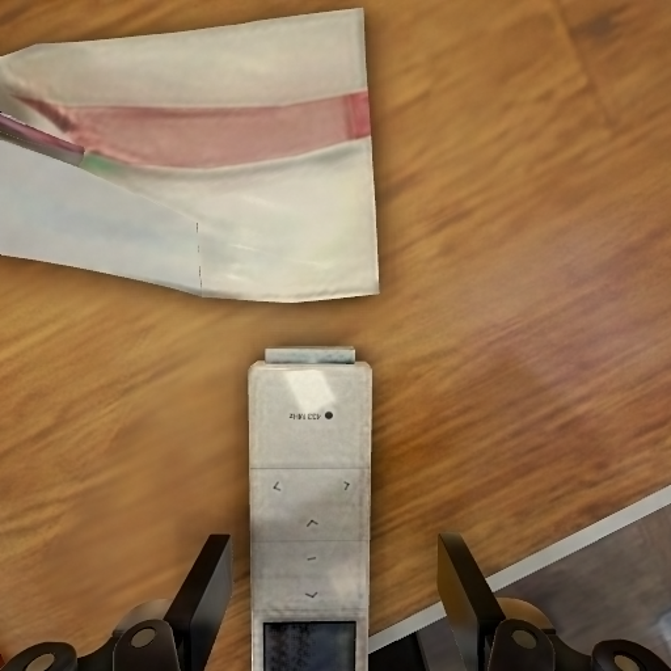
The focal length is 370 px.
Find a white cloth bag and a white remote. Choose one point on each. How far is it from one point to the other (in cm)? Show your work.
White cloth bag: pixel (281, 93), depth: about 13.1 cm
White remote: pixel (319, 488), depth: about 13.5 cm
Gap across the image: about 14.1 cm
Depth gap = 13.5 - 13.1 = 0.4 cm
Distance = sqrt(gap across the image^2 + depth gap^2) = sqrt(14.1^2 + 0.4^2) = 14.1 cm
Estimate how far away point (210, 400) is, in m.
0.15
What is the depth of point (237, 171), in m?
0.13
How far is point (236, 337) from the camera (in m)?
0.14
